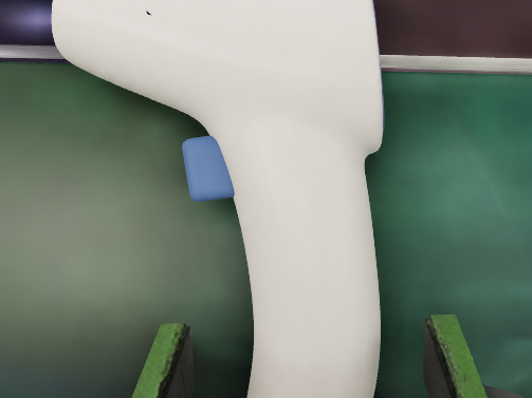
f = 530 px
Q: Tell me whether the jaws would still fall short of the spot at pixel 362,32 once pushed 2 cm along their axis. Write 1 for yes and 0 for no.
A: 0
Q: How would the gripper need to translate, in its own coordinates, for its tips to touch the spot at pixel 102,13? Measure in centimetres. Positive means right and up and forward.
A: [-5.0, +9.2, +1.1]
Q: How far left/right must the TCP travel to sit in line with the spot at pixel 362,32? Measure in centimetres. Positive means right.
A: +1.5
Q: Looking at this photo, what's the depth of the spot at pixel 334,133? Measure in centimetres.
A: 14.1
Q: How far is the spot at pixel 334,133 displaced sideways from the gripper fingers? Measure in centimetres. Positive means right.
A: +0.8
